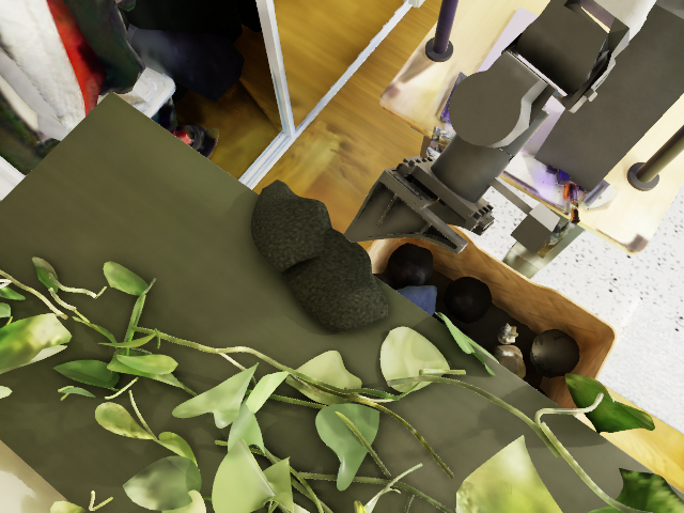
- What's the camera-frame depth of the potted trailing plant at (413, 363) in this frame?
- 64.8 cm
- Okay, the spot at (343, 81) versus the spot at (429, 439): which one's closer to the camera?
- the spot at (429, 439)
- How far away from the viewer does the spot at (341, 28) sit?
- 216.2 cm
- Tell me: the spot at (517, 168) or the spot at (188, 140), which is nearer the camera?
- the spot at (517, 168)
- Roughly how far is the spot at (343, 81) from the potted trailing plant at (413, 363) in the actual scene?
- 201.3 cm
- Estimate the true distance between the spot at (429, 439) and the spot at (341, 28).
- 186.0 cm
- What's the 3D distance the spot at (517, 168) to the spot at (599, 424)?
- 73.1 cm
